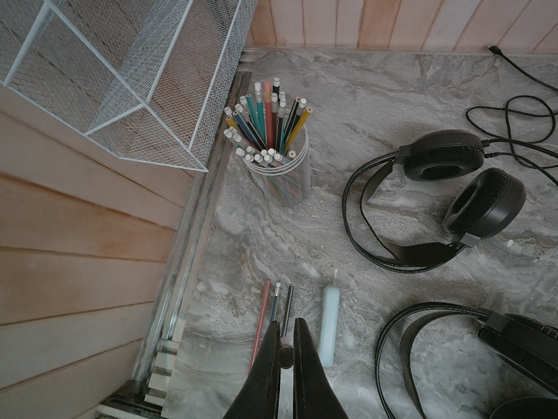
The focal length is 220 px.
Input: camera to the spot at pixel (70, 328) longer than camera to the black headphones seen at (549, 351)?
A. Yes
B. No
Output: A
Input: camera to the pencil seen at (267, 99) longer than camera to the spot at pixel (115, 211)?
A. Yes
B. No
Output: B
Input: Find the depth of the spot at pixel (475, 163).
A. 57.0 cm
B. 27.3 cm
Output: B
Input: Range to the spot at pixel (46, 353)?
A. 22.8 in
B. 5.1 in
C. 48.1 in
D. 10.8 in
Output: D
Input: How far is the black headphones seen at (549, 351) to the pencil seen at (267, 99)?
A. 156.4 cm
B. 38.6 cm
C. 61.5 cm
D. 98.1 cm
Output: B
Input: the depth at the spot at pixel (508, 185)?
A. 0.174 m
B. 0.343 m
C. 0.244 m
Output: C
